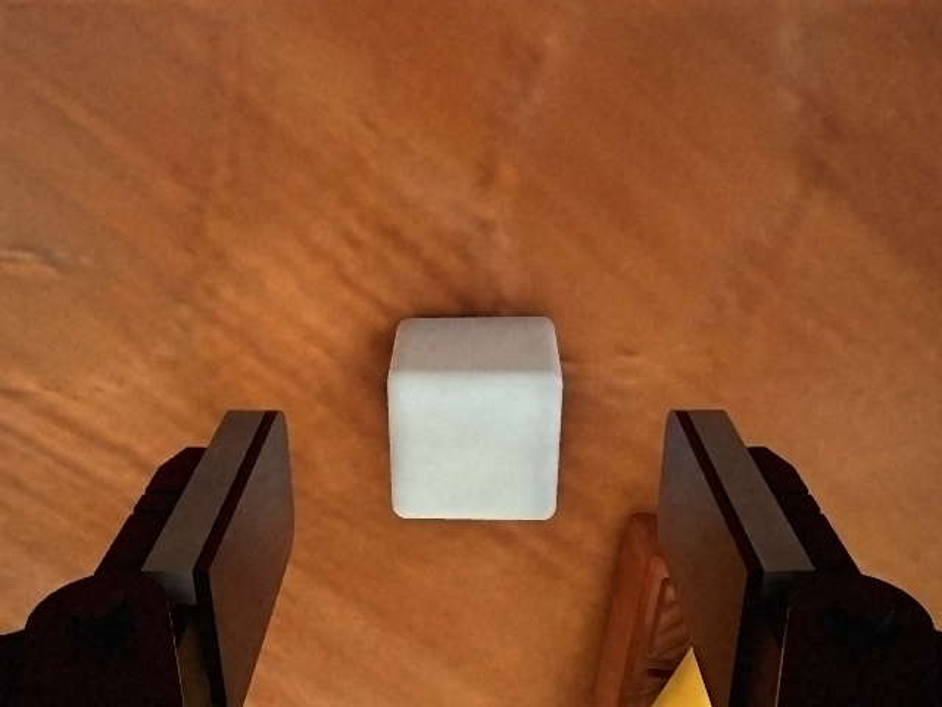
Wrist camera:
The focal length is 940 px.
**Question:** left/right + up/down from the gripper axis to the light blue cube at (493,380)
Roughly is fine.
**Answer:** Right 0.00m, up 0.01m.

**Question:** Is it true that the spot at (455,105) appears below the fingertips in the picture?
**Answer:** No.

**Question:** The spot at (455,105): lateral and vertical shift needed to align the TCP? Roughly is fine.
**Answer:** Left 0.00m, up 0.04m.

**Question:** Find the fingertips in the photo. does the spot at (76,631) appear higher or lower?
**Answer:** Lower.

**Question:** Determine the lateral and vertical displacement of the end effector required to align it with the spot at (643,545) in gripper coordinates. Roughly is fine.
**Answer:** Right 0.03m, down 0.03m.

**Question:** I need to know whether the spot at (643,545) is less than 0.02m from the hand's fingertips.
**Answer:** No.

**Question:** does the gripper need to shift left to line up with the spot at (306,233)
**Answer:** Yes.

